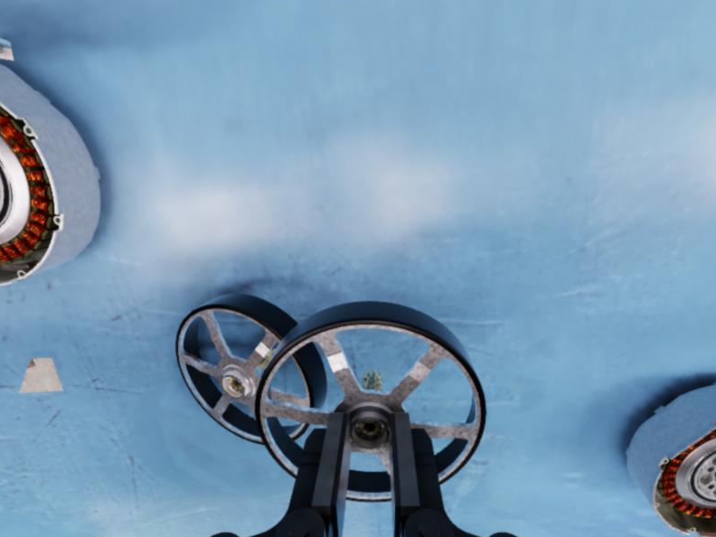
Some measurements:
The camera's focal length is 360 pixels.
Is the motor housing seen at [19, 194] found on the right side of the jaws from the camera's view?
No.

what's the forward distance to the motor housing seen at [19, 194] from the fingertips along the gripper's axis
Answer in inches.
2.5

